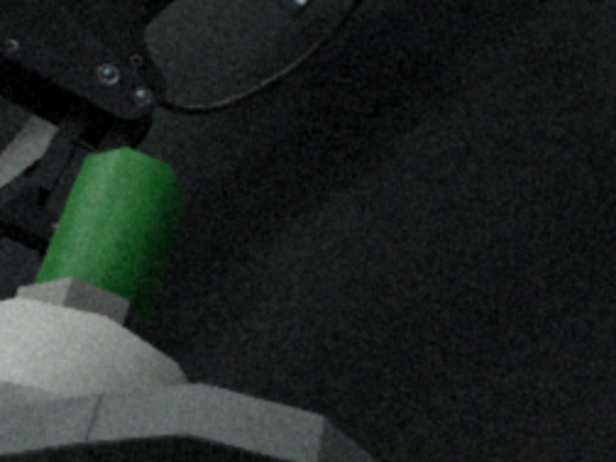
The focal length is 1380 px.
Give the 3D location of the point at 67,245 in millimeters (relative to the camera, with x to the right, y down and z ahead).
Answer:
(-40, 2, 228)

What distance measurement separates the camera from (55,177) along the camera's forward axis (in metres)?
0.344

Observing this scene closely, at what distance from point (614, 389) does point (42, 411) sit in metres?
0.182

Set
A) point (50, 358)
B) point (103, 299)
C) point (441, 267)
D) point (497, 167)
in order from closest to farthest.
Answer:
point (50, 358), point (103, 299), point (441, 267), point (497, 167)

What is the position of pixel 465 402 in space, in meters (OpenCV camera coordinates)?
(0.036, 0.040, 0.324)

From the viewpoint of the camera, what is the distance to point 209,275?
15.59 inches

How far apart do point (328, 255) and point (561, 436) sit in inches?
3.87

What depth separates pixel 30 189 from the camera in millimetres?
341

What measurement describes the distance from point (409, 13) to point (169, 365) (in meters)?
0.287

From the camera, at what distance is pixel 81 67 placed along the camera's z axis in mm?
349

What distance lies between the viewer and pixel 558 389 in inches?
12.50

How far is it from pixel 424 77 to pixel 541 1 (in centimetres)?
4.6

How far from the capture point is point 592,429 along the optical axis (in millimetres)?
306

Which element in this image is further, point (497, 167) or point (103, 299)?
point (497, 167)

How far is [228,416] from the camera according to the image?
0.152 metres

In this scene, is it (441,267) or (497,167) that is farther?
(497,167)

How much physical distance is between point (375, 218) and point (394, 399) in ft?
0.232

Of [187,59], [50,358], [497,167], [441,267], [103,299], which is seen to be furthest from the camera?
[187,59]

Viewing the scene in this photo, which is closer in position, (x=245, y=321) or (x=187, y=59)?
(x=245, y=321)

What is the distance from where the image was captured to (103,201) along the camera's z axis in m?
0.234

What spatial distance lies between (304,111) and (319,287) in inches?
3.47

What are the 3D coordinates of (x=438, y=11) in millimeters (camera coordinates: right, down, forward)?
(43, -73, 461)

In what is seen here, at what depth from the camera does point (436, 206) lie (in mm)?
383
